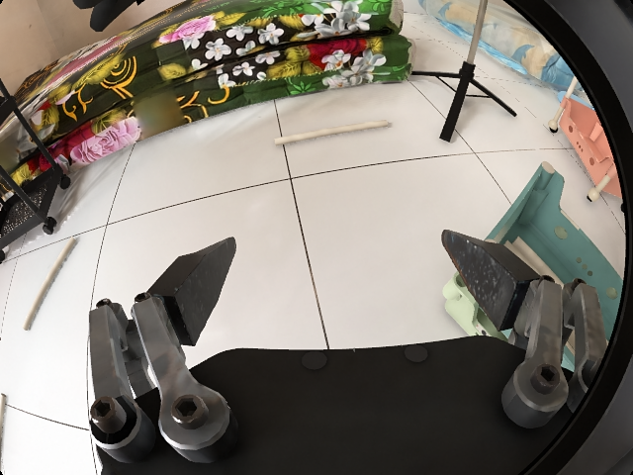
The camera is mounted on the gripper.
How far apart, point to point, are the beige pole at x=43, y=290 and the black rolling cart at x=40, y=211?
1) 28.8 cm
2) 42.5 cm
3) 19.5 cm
3)

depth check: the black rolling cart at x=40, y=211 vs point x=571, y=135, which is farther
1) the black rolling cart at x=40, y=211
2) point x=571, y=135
2)

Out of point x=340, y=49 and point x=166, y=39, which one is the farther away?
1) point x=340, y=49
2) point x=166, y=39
1)

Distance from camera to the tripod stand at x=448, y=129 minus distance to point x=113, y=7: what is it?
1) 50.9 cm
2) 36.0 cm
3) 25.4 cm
1)

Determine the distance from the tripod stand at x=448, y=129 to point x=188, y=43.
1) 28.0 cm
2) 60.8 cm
2)

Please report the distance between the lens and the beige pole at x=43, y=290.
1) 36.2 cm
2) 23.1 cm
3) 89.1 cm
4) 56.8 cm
1)

